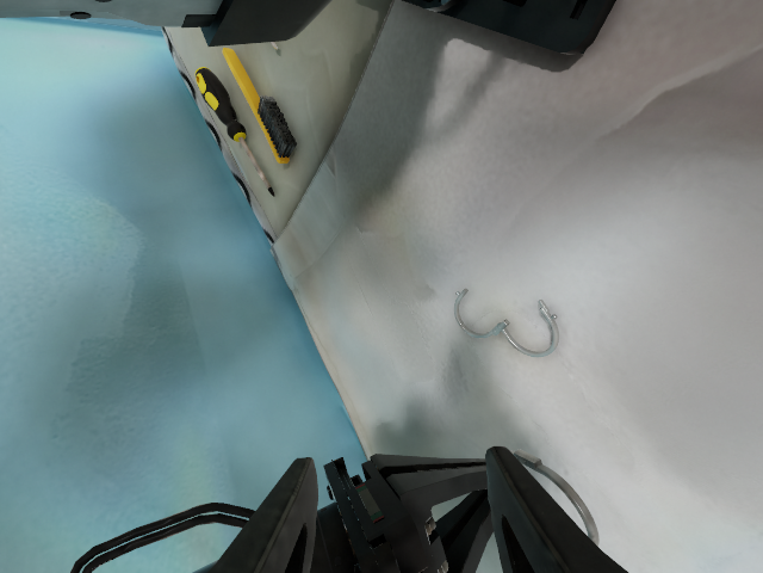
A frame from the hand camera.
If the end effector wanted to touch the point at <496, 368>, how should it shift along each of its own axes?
Right by 88 mm, down by 87 mm and forward by 155 mm

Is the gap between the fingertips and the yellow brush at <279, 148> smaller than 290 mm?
No

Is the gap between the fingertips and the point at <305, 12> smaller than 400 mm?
Yes

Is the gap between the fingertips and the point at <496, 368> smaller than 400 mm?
Yes

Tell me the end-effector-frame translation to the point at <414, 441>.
Right by 31 mm, down by 219 mm and forward by 198 mm

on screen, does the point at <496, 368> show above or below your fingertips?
Above

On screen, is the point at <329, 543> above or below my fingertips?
Below

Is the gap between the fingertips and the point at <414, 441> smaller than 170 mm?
No

